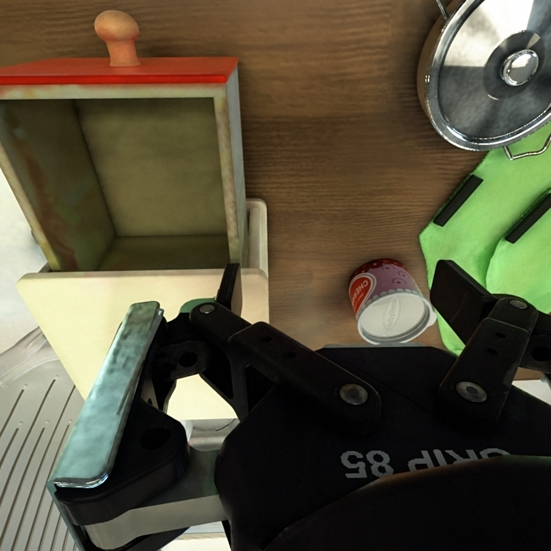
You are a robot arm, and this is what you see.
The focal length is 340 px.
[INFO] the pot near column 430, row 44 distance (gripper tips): 15.8 centimetres
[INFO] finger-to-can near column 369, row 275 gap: 15.2 centimetres
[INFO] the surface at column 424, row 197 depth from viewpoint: 28.7 centimetres
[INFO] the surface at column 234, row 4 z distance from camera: 20.5 centimetres
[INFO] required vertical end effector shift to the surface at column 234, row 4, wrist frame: up by 12.8 centimetres
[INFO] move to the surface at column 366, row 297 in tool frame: right by 5.3 centimetres, down by 7.8 centimetres, forward by 10.2 centimetres
